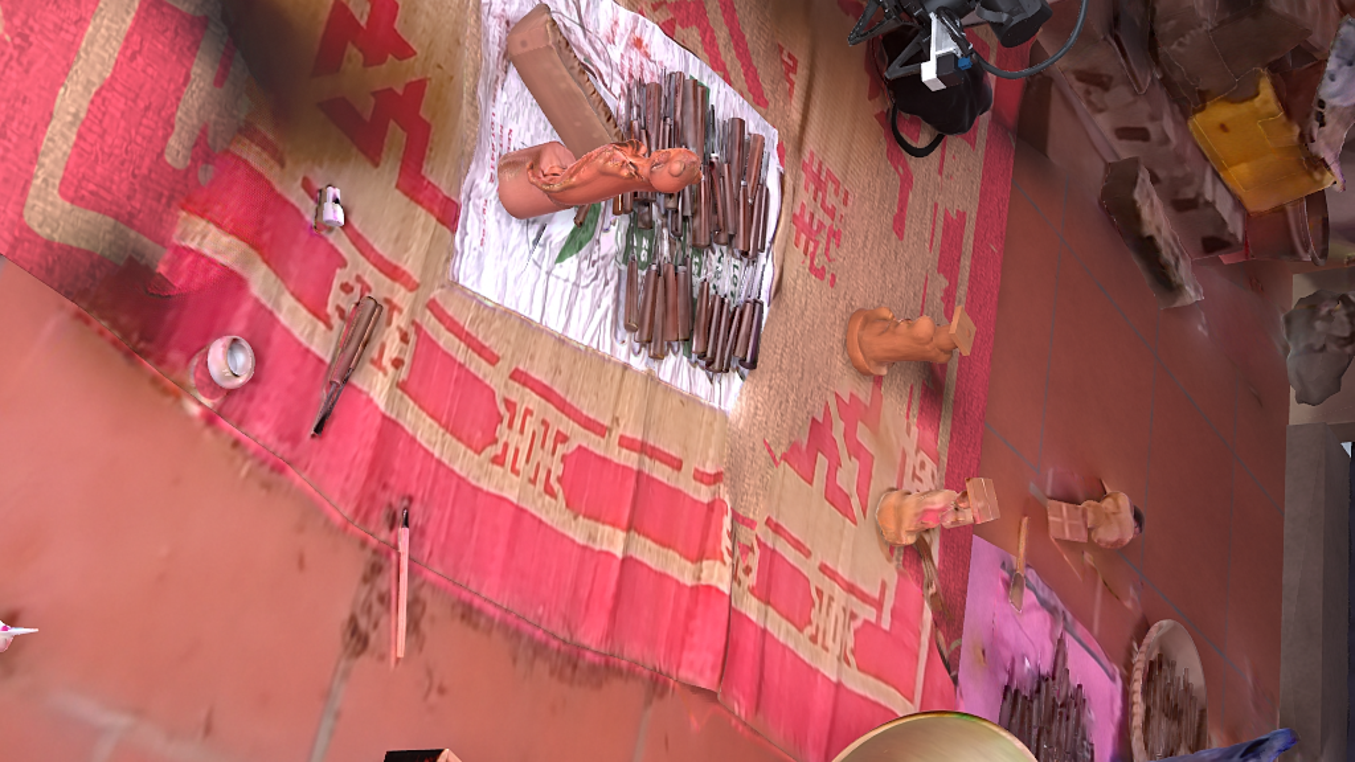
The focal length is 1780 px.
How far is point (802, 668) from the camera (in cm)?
256.5
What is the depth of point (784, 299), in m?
2.626
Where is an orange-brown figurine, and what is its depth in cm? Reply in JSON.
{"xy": [870, 353], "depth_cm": 276.7}
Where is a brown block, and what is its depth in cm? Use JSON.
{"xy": [552, 52], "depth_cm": 213.6}
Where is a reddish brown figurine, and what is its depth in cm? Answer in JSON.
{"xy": [557, 171], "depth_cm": 208.9}
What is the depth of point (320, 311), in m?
1.869
